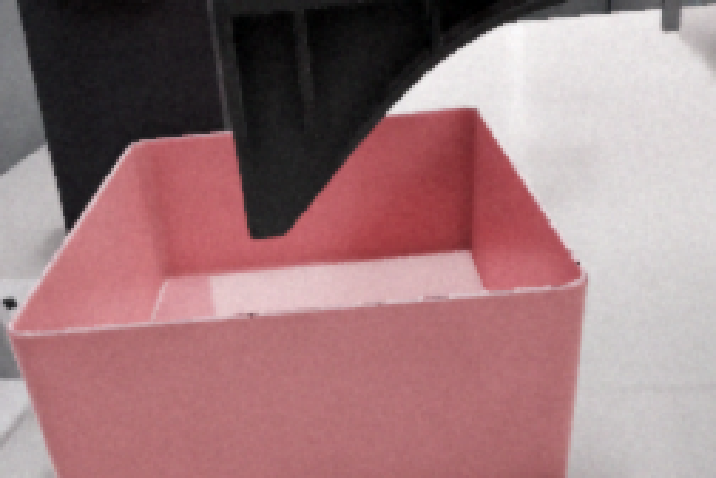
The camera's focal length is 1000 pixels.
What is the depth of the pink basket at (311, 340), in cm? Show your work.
Actual size ≈ 23.0 cm
Edge pixels: (8, 336), (587, 295)
Apparent size = sqrt((587 - 8)^2 + (336 - 295)^2) = 580 px
Depth = focal length * actual size / apparent size = 1000 * 23.0 / 580 = 39.7 cm
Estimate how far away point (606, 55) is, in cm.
126.8
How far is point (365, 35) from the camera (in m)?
0.295
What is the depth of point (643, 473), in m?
0.443
